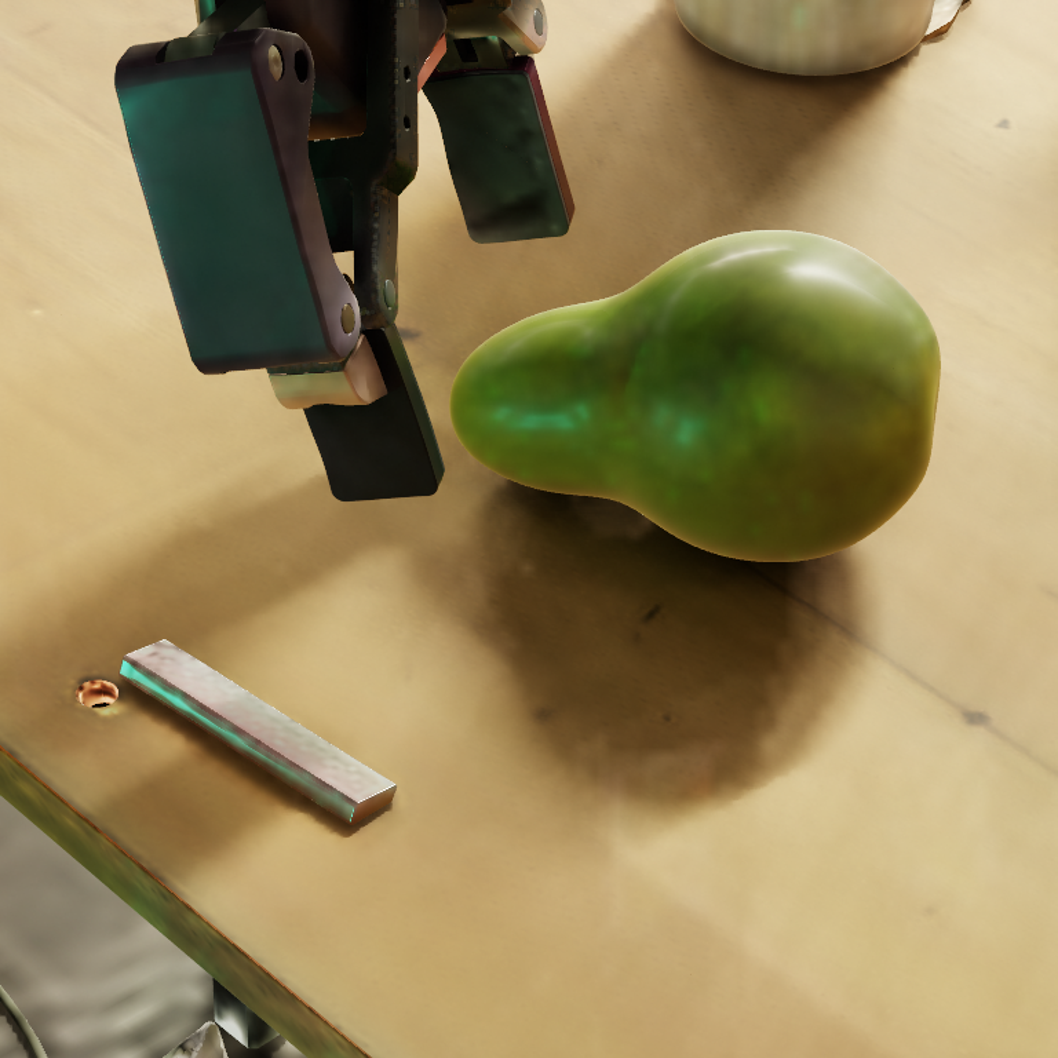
Planning a pinch grasp on the green avocado: how wide is it? A rough figure will do.
Answer:
Roughly 3 inches.
Camera-to-green avocado range? A rough figure will do.
Answer:
Roughly 28 inches.
Find the depth of the small flat strip. A rough figure will do.
Answer:
Roughly 27 inches.
